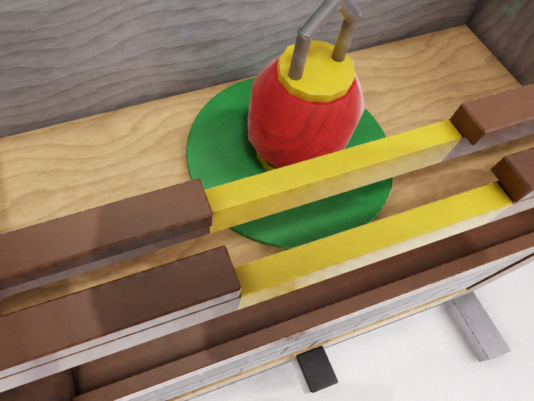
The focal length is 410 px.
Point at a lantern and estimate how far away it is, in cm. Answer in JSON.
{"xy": [325, 95], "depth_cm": 10.6}
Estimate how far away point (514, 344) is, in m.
0.227
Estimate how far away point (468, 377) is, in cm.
21.8
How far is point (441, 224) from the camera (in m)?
0.064
